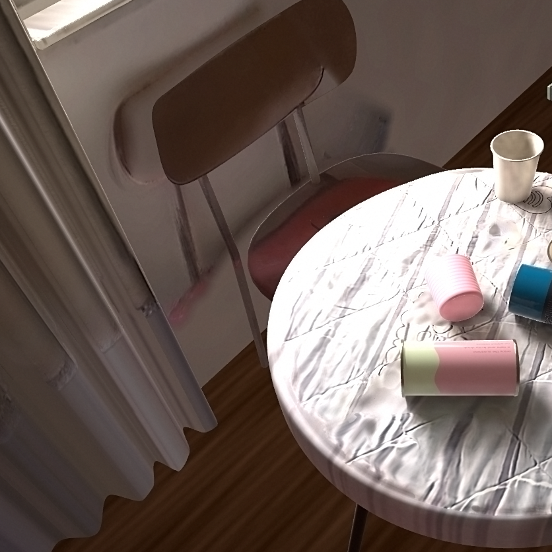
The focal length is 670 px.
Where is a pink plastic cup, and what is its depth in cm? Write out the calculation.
Position in the image: (459, 286)
Opposite edges: (442, 256), (467, 318)
Span in the image = sqrt((467 - 442)^2 + (318 - 256)^2) = 67 px
Real span ≈ 8.5 cm
Depth = focal length * real span / span in the image = 670 * 8.5 / 67 = 85.0 cm
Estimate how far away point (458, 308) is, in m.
0.837
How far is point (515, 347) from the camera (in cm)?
74.3
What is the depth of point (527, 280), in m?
0.806
